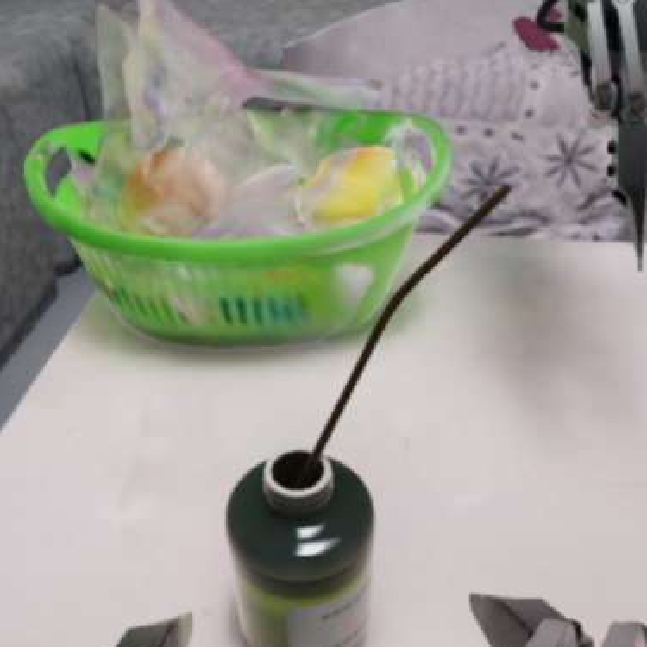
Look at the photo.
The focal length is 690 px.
Query: So is the green plastic basket @ column 228, row 275 further from the camera than 20 centimetres, would you say?
Result: Yes.
Query: From this vantage point, how far off is the clear plastic bag @ column 178, row 97?
Result: Estimated at 36.1 centimetres.
Query: In terms of distance from the camera, does the point at column 35, row 0 exceed the dark brown wire @ column 445, row 245?
Result: Yes.
